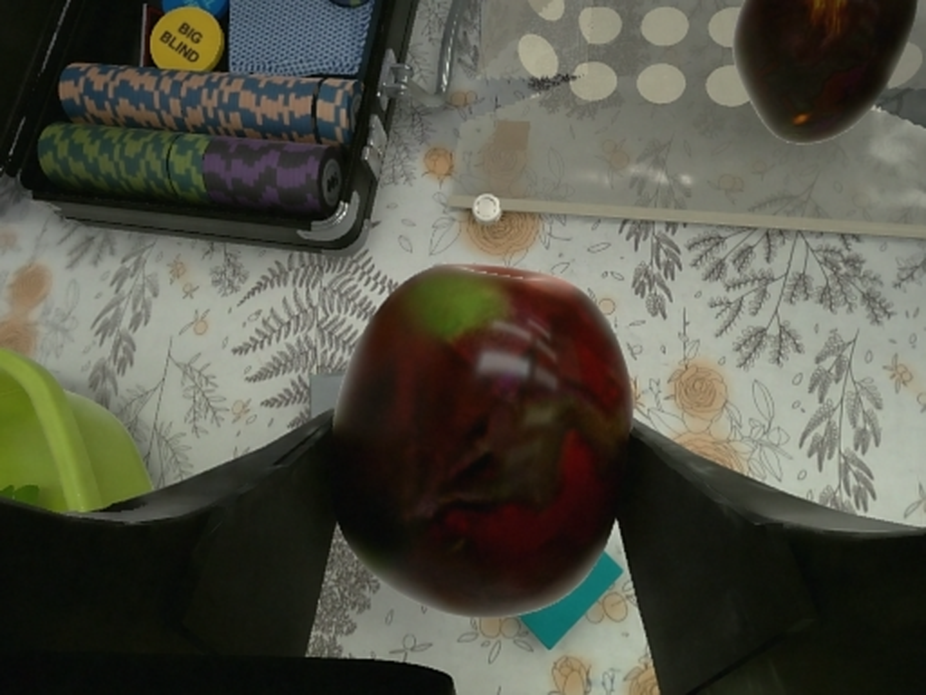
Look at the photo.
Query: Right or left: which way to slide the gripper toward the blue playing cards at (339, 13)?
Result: left
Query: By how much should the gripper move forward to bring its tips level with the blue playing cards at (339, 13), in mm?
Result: 292 mm
